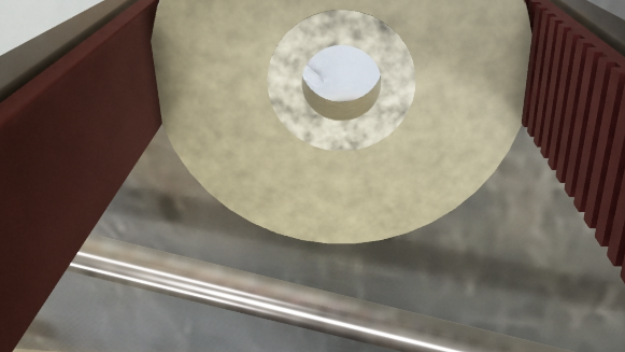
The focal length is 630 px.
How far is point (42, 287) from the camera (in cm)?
6.8
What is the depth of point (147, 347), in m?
0.299
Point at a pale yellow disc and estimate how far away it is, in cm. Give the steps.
Position in the image: (459, 22)
Opposite edges: (154, 66), (528, 66)
Size in the image = 528 - 154 = 374 px
Actual size: about 6.5 cm
Distance = focal length * actual size / size in the image = 630 * 6.5 / 374 = 10.9 cm
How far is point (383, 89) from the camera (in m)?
0.110
